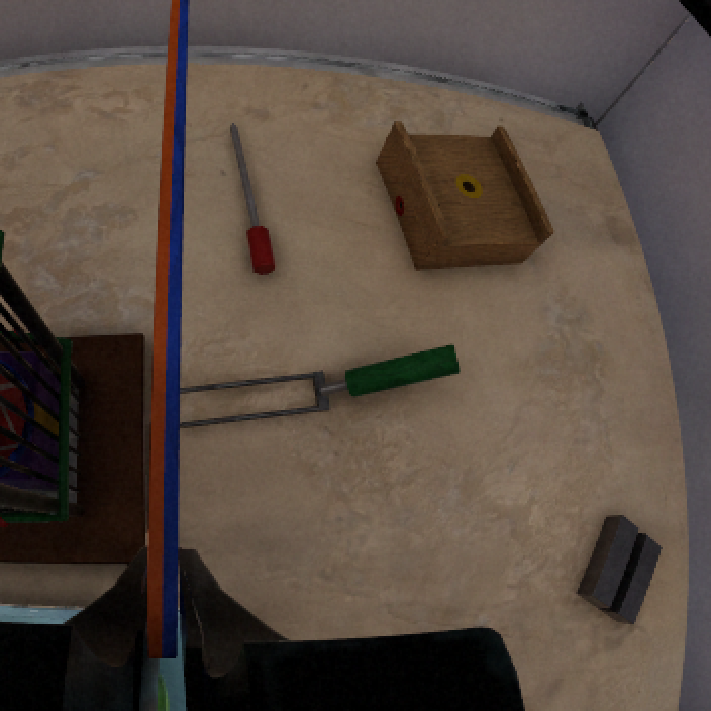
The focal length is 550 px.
Looking at the narrow fork at pixel x=411, y=372 and the light brown wooden block at pixel x=463, y=225, the camera sits closer to the narrow fork.
Looking at the thin square panel at pixel x=172, y=322 and the black barred tower at pixel x=37, y=526, the camera sits closer to the thin square panel.
Looking at pixel x=324, y=116 and pixel x=453, y=366, the camera sits closer to pixel x=453, y=366.
